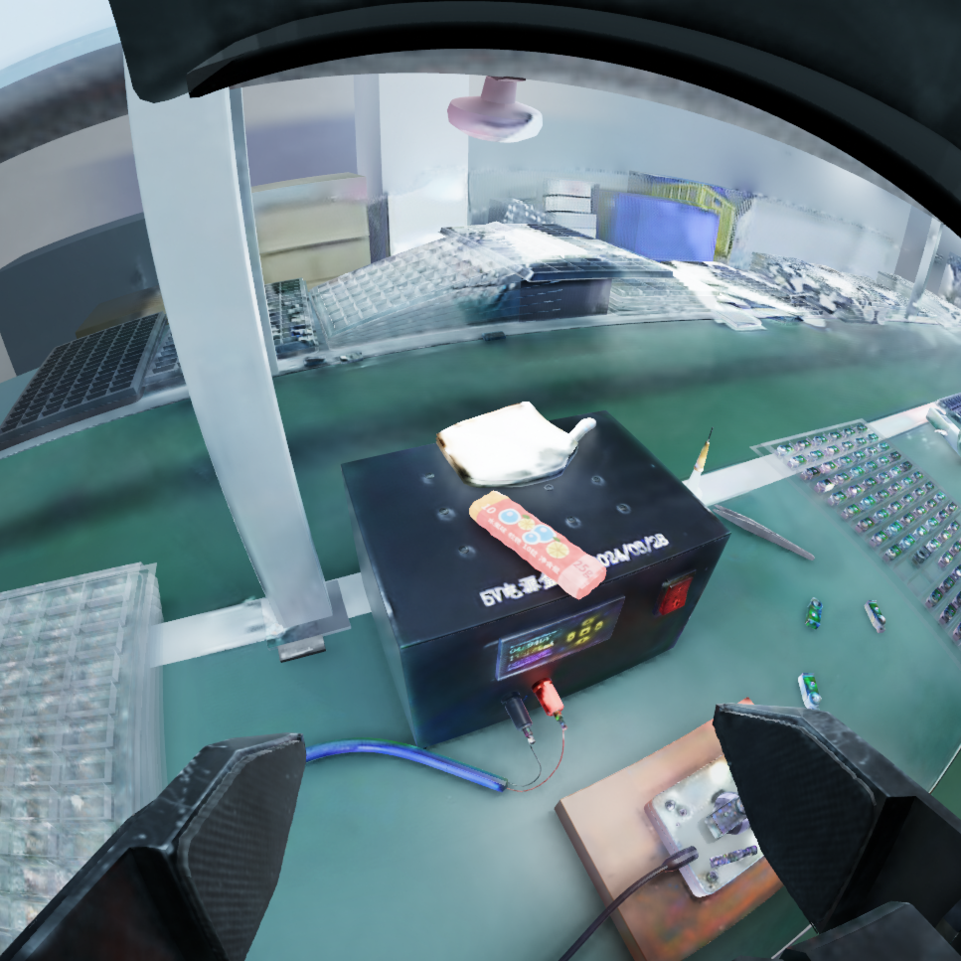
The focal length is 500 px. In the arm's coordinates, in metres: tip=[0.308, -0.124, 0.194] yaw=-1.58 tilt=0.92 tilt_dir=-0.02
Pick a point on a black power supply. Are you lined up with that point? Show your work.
Black power supply: pixel (447, 663)
Spot straight below the gripper: (478, 869)
Error right in the picture ≈ -0.017 m
Error up in the picture ≈ 0.087 m
Picture right, in the arm's axes = (cos(yaw), sin(yaw)) = (cos(-1.58), sin(-1.58)) = (-0.009, -1.000)
Picture up, in the arm's axes = (-sin(yaw), cos(yaw)) = (1.000, -0.009)
Move = error right × picture right + error up × picture up = -0.017 × (-0.009, -1.000) + 0.087 × (1.000, -0.009) = (0.087, 0.016) m
New position = tip + move = (0.308, -0.124) + (0.087, 0.016) = (0.395, -0.108) m
Distance to move = √(0.087² + 0.016²) = 0.088 m
Lined up (within 0.02 m)? 0.088 ≥ 0.02, so no
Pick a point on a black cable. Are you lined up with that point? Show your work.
Black cable: pixel (672, 864)
Spot straight below the gripper: (478, 869)
Error right in the picture ≈ 0.098 m
Error up in the picture ≈ -0.013 m
Picture right, in the arm's axes = (cos(yaw), sin(yaw)) = (cos(-1.58), sin(-1.58)) = (-0.009, -1.000)
Picture up, in the arm's axes = (-sin(yaw), cos(yaw)) = (1.000, -0.009)
Move = error right × picture right + error up × picture up = 0.098 × (-0.009, -1.000) + (-0.013) × (1.000, -0.009) = (-0.014, -0.098) m
New position = tip + move = (0.308, -0.124) + (-0.014, -0.098) = (0.294, -0.222) m
Distance to move = √((-0.014)² + (-0.098)²) = 0.099 m
Lined up (within 0.02 m)? 0.099 ≥ 0.02, so no
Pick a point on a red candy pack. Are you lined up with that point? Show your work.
Red candy pack: pixel (562, 558)
Spot straight below the gripper: (478, 869)
Error right in the picture ≈ 0.039 m
Error up in the picture ≈ 0.124 m
Picture right, in the arm's axes = (cos(yaw), sin(yaw)) = (cos(-1.58), sin(-1.58)) = (-0.009, -1.000)
Picture up, in the arm's axes = (-sin(yaw), cos(yaw)) = (1.000, -0.009)
Move = error right × picture right + error up × picture up = 0.039 × (-0.009, -1.000) + 0.124 × (1.000, -0.009) = (0.124, -0.040) m
New position = tip + move = (0.308, -0.124) + (0.124, -0.040) = (0.432, -0.164) m
Distance to move = √(0.124² + (-0.040)²) = 0.130 m
Lined up (within 0.02 m)? 0.130 ≥ 0.02, so no
